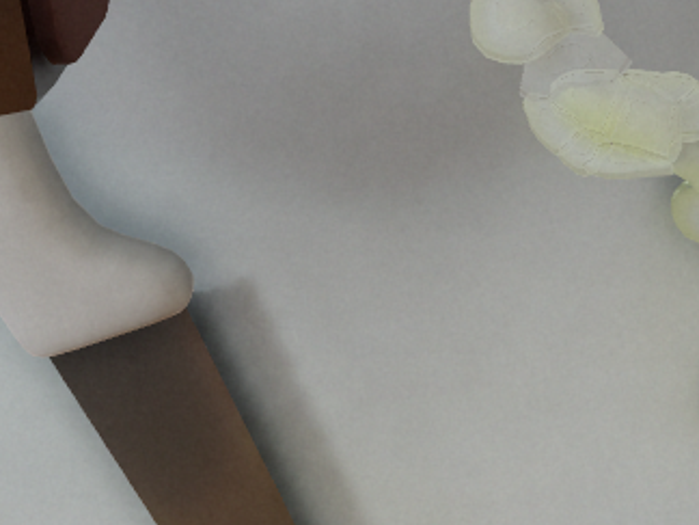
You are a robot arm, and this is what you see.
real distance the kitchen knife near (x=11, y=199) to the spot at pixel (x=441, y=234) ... 89 millimetres.
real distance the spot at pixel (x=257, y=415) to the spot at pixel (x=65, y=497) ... 57 millimetres.
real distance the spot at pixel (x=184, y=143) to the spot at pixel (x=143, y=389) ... 59 millimetres.
